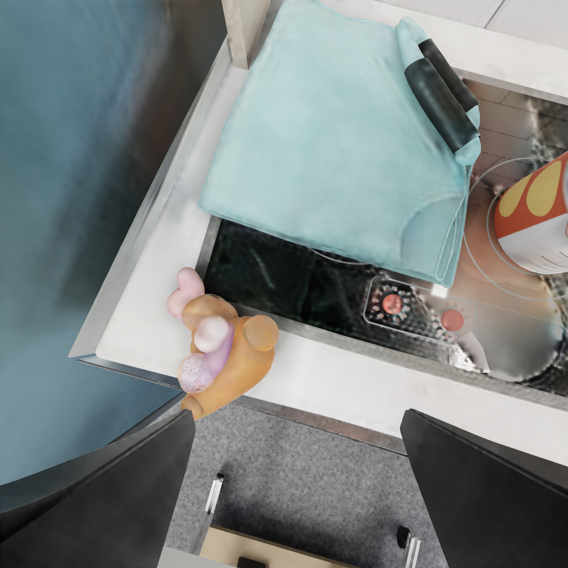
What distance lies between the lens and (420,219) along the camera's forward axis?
19.8cm

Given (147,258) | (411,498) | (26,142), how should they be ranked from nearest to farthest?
1. (26,142)
2. (147,258)
3. (411,498)

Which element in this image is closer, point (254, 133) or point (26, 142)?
point (26, 142)

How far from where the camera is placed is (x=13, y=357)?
0.197 m

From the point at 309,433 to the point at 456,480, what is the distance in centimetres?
79.6

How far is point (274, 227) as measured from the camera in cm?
20.0

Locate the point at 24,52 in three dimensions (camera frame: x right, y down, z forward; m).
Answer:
(-0.117, -0.104, 0.153)

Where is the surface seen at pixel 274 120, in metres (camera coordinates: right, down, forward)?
(-0.006, -0.099, 0.205)

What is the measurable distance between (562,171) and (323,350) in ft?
0.495

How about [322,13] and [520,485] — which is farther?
[322,13]

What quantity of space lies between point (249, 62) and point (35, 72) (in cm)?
12.3

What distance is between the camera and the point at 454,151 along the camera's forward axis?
0.603 ft

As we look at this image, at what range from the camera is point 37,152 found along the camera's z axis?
17.5 cm

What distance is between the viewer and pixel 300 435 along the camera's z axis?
816 millimetres

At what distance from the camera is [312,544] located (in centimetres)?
79.0

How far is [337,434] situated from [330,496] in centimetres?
74.6

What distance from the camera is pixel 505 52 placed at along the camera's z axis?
0.753ft
